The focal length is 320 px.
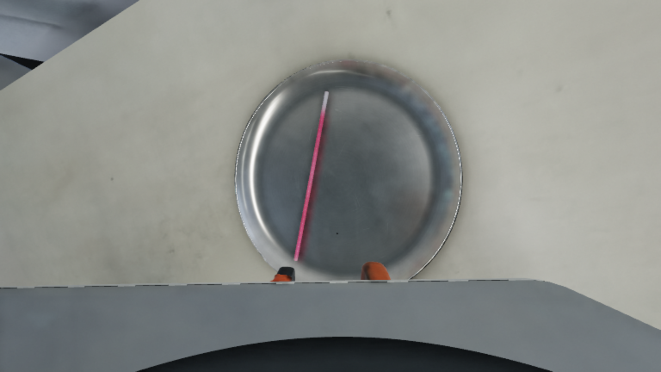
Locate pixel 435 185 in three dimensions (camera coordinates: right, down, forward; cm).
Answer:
(10.9, 0.0, 32.6)

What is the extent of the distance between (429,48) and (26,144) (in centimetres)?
67.7

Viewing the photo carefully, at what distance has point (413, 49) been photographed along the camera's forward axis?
33.3 cm

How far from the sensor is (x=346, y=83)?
355 millimetres

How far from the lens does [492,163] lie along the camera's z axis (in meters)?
0.310

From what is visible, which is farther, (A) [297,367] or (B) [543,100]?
(B) [543,100]

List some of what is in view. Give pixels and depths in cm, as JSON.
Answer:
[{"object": "round metal plate", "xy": [392, 183], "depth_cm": 34.1}, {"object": "pink thin stick", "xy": [314, 160], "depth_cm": 36.4}]

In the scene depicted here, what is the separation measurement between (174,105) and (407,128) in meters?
0.322

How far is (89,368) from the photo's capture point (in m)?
0.014

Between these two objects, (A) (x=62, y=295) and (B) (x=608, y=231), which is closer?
(A) (x=62, y=295)

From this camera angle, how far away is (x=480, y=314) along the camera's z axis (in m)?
0.018

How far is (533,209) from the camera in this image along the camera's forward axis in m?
0.300

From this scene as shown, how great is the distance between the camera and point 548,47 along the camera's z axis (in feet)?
0.961

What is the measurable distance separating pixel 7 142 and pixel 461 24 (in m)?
0.763

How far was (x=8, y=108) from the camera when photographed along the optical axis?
567 millimetres

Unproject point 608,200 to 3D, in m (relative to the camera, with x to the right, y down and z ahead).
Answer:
(0.247, 0.013, 0.280)

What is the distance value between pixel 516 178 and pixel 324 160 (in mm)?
197

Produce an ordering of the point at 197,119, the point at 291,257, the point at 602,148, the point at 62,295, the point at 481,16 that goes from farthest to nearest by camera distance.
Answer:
the point at 197,119 → the point at 291,257 → the point at 481,16 → the point at 602,148 → the point at 62,295
